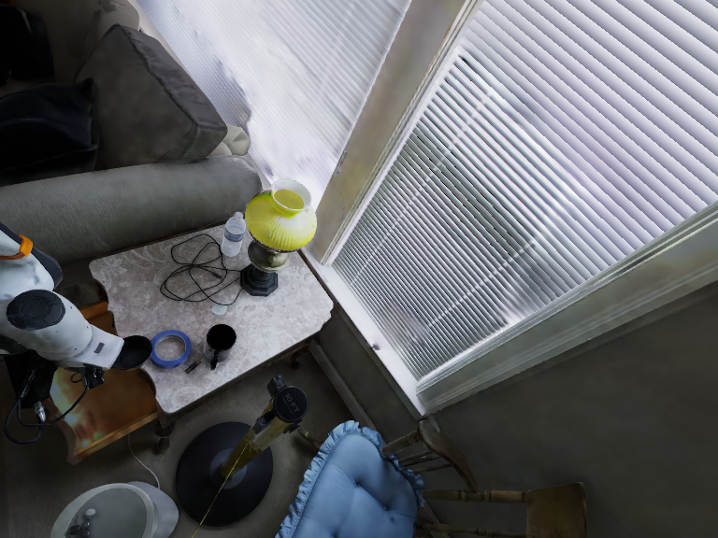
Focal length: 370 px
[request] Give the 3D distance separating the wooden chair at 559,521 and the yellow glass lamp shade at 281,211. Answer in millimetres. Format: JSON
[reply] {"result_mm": 1067}
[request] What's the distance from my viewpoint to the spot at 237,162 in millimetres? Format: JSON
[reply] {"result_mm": 1390}
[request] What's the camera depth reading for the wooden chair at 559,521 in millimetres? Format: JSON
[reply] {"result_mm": 929}
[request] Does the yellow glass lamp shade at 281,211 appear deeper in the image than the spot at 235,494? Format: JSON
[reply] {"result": false}
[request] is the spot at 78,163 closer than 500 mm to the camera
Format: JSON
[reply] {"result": false}
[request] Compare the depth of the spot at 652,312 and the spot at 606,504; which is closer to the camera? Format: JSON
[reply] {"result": "spot at 652,312"}
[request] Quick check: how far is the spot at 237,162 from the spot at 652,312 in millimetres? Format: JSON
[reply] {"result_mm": 1330}
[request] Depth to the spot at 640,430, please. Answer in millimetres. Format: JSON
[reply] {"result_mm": 825}
